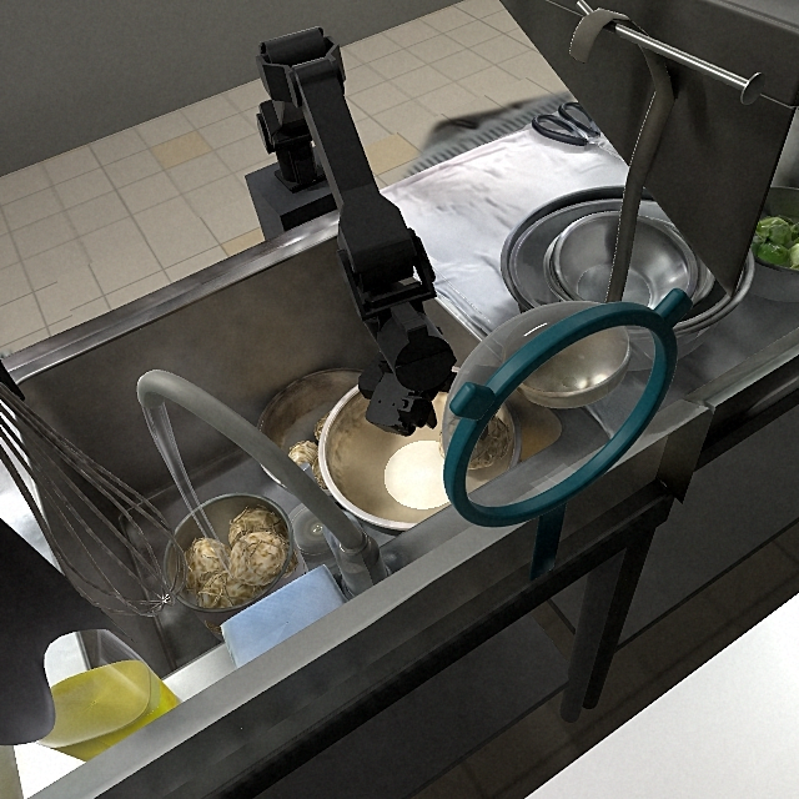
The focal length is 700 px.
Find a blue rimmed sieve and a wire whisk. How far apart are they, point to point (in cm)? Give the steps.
Blue rimmed sieve: pixel (503, 456), depth ≈ 52.1 cm
Wire whisk: pixel (54, 436), depth ≈ 25.8 cm
Gap in the image plane ≈ 20.8 cm
Depth gap = 52.1 - 25.8 = 26.3 cm
Total distance = √(gap in the image plane² + depth gap²) = √(20.8² + 26.3²) = 33.5 cm
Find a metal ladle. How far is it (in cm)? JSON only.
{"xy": [651, 137], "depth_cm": 43.6}
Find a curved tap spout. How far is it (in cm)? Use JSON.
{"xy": [358, 564], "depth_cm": 59.0}
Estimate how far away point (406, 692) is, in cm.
61.3
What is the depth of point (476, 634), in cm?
61.4
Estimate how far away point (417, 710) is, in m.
1.171
